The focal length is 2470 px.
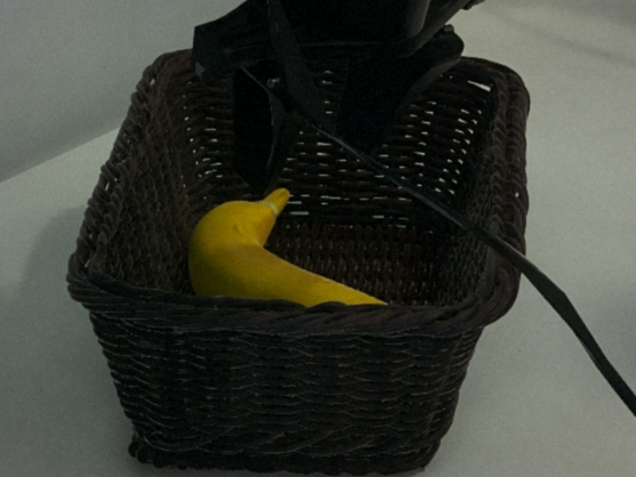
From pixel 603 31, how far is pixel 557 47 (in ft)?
0.138

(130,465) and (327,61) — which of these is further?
(327,61)

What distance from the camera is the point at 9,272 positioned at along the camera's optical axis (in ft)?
4.229

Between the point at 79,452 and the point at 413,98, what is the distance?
0.220 meters

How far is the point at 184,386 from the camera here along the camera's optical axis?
1068 mm

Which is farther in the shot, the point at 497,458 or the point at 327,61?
the point at 327,61

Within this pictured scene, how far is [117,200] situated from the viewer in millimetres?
1121

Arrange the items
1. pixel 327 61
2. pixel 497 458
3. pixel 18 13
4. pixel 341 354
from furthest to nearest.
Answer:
pixel 18 13, pixel 327 61, pixel 497 458, pixel 341 354

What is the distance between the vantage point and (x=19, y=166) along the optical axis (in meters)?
1.421

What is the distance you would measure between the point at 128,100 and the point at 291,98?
0.546m

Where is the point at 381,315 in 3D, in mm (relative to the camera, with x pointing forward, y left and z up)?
(1025, -26, -32)

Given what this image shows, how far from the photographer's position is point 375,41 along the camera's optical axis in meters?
1.034

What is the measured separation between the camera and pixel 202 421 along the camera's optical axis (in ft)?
3.548

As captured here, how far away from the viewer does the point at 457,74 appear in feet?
4.201

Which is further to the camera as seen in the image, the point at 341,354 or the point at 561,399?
the point at 561,399

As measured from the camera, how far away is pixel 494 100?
1267 mm

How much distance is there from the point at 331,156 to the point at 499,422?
21.6cm

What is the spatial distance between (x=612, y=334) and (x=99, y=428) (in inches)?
10.29

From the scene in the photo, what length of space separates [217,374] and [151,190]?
161 mm

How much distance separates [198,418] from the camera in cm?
108.2

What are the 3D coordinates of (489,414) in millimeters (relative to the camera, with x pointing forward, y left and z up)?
(1149, -80, -82)

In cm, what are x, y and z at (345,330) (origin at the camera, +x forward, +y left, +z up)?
(102.8, -1.1, -3.8)

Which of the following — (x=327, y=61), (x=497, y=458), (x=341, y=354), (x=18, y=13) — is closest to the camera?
(x=341, y=354)
